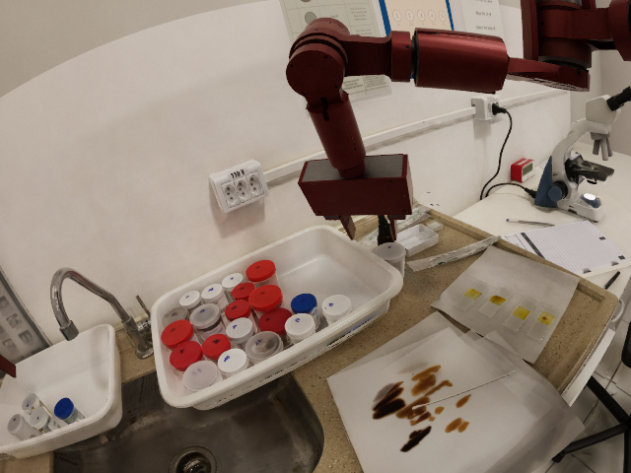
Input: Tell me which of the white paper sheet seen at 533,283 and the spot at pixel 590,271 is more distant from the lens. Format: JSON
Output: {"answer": "spot at pixel 590,271"}
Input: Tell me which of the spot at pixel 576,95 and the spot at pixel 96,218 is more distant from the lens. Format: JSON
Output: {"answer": "spot at pixel 576,95"}
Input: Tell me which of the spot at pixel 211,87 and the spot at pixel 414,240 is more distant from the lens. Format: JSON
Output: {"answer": "spot at pixel 414,240"}
